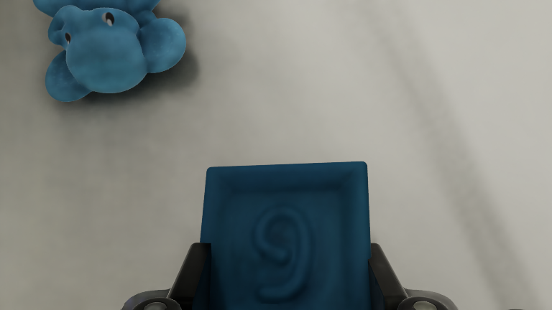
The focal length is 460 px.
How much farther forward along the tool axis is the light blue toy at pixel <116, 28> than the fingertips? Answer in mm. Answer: Roughly 92 mm
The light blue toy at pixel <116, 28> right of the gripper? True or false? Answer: False
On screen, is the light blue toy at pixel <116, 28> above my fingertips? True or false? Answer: True
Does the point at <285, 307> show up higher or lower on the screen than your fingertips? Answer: Lower
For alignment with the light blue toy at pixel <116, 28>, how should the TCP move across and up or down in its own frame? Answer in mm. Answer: Left 81 mm, up 79 mm
